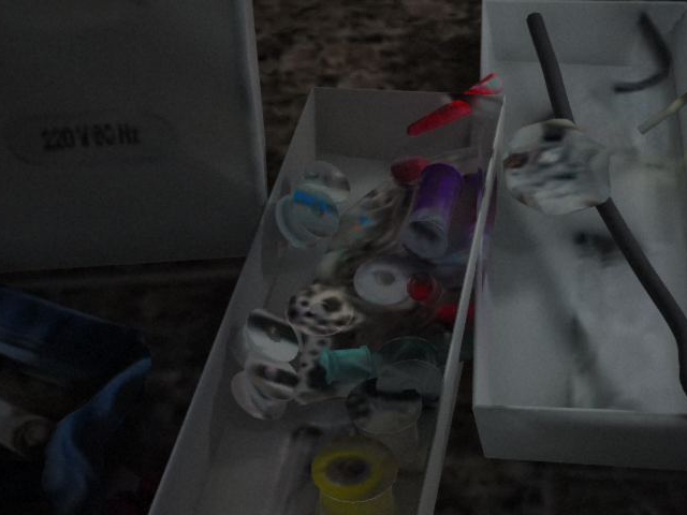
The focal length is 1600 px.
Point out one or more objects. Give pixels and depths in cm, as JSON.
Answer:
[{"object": "small red cylinder", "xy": [423, 287], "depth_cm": 49.6}, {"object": "purple thread spool", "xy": [446, 185], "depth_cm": 53.2}, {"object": "transparent bobbin", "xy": [395, 363], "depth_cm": 47.2}]

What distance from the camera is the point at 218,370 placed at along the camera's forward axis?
0.481 metres

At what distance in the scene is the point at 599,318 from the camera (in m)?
0.532

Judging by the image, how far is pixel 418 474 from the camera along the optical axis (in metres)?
0.476

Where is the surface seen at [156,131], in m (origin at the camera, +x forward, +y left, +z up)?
(0.506, 0.059, 0.040)

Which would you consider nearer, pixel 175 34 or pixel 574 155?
pixel 175 34

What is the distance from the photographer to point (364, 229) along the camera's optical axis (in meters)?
0.535

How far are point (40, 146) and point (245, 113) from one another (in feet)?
0.215

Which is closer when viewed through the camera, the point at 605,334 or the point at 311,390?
the point at 311,390

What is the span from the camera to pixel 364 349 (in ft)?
1.597

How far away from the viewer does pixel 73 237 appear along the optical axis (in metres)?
0.529

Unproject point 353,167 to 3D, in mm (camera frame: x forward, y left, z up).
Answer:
(589, -4, 33)

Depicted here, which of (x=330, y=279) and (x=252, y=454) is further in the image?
(x=330, y=279)

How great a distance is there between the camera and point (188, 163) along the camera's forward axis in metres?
0.515

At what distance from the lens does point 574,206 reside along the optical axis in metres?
0.524

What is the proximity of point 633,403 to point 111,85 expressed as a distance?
7.53 inches

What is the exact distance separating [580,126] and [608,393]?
0.440ft

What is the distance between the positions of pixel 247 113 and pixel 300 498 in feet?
0.401
